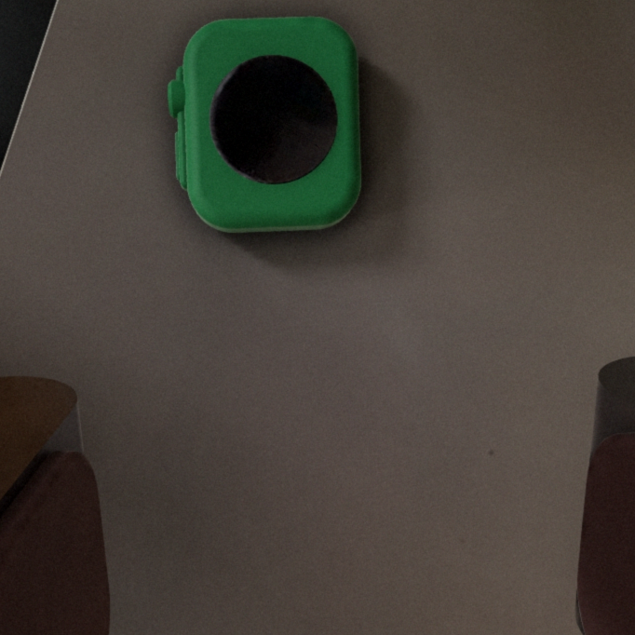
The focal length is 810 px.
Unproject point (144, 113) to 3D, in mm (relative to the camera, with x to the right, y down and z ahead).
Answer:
(-40, -48, 187)

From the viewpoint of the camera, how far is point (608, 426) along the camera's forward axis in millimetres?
93

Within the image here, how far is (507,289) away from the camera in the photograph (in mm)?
193

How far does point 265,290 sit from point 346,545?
0.206 feet

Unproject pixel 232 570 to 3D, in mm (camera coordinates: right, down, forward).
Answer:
(-20, 59, 187)

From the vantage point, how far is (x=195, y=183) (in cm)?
17.6

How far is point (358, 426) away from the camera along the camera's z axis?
19.0 centimetres

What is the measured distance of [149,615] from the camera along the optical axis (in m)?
0.185

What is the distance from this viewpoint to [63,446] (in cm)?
8.6

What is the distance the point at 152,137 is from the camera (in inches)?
7.38

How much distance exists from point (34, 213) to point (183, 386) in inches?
2.10

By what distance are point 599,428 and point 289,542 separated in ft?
0.354

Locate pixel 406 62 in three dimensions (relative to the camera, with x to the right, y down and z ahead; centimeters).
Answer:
(2.1, -5.9, 19.2)

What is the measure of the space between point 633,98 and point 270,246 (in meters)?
0.092

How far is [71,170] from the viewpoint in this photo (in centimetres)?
18.6

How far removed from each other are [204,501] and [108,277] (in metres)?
0.057

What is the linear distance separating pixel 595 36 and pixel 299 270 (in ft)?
0.290

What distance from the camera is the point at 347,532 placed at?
0.620 ft
